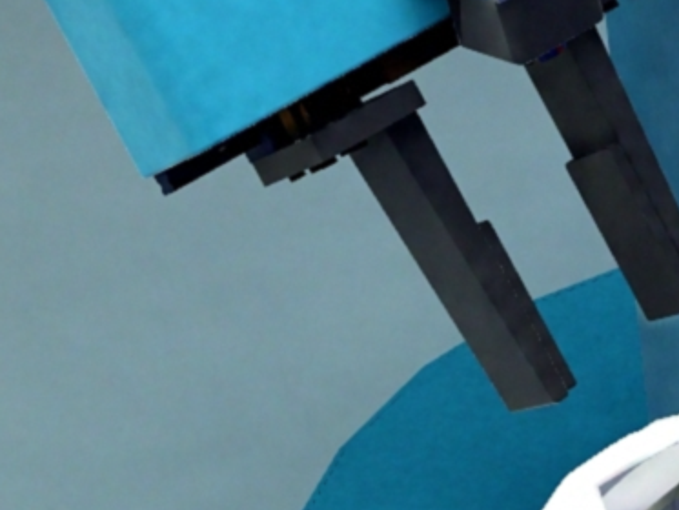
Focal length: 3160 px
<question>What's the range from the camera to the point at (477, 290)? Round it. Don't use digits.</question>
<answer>Sixty-eight centimetres.</answer>
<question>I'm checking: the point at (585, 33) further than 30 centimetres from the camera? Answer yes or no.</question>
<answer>Yes.</answer>
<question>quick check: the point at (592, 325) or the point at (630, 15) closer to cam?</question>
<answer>The point at (630, 15).</answer>
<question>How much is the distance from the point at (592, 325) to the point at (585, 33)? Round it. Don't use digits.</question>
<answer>Ninety-six centimetres.</answer>
